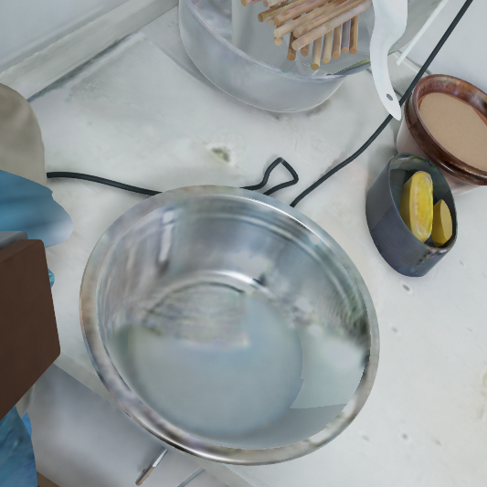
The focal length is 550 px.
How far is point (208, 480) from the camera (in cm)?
57.2
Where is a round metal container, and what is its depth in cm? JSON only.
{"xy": [241, 364], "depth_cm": 50.5}
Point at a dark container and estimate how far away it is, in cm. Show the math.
Location: (389, 191)
Endpoints: (375, 179), (448, 252)
Size in the image = √((448 − 375)² + (252 − 179)²) = 103 px
True size ≈ 12.3 cm
Distance = focal length × true size / size in the image = 550 × 12.3 / 103 = 65.7 cm
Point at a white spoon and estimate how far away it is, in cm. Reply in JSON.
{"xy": [393, 5], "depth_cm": 59.6}
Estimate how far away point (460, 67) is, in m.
0.743
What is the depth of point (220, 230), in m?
0.504
